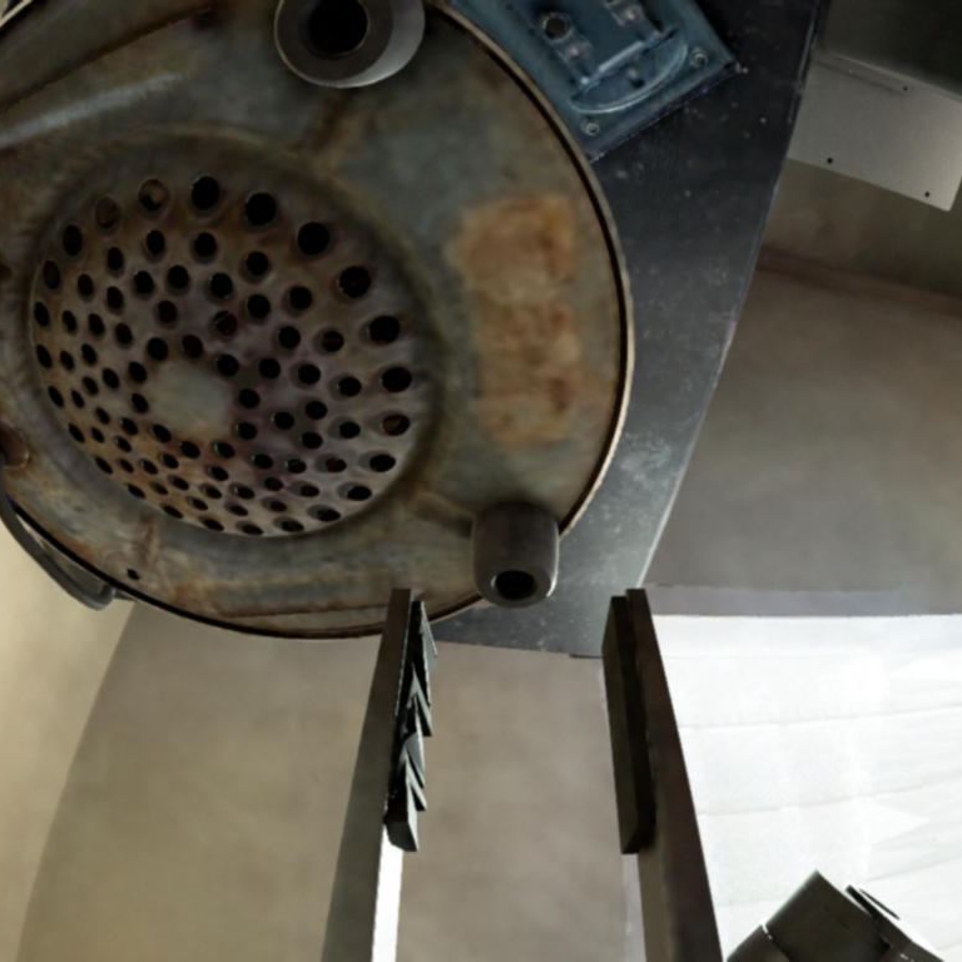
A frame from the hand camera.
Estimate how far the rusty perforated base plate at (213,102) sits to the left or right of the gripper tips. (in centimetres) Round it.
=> left by 5 cm
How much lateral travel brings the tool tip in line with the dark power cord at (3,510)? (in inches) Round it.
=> left by 5 in
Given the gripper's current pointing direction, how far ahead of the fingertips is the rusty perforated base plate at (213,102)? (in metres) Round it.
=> 0.03 m
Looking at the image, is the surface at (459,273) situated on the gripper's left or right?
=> left
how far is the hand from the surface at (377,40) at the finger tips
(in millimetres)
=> 109 mm
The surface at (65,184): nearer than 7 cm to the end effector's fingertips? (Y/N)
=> N
